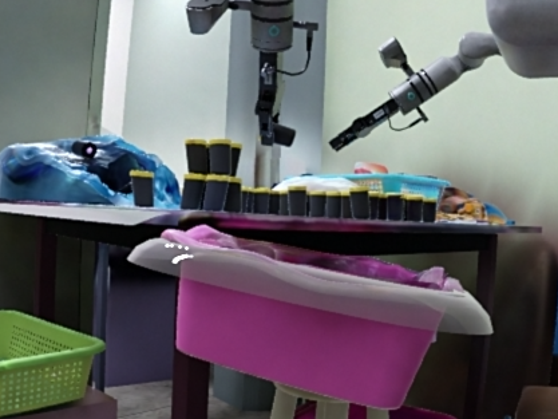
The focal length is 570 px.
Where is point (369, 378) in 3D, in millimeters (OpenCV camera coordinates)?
(75, 137, 444)

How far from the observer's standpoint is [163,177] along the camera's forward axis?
108.2 centimetres

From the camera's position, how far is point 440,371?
5.590ft

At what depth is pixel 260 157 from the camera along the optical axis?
204.0cm

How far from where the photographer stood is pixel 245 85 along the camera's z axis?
2094mm

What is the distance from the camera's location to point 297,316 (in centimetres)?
45.7

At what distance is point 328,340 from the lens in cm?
45.1

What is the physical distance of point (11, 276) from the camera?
4.015 ft

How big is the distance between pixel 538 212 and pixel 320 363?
50.03 inches

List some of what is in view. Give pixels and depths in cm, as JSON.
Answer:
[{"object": "stool", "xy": [285, 396], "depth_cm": 62.1}]

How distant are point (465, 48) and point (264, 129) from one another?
18.23 inches

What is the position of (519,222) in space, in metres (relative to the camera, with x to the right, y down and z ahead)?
(0.701, 0.045, 1.547)

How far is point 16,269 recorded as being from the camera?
4.057 feet
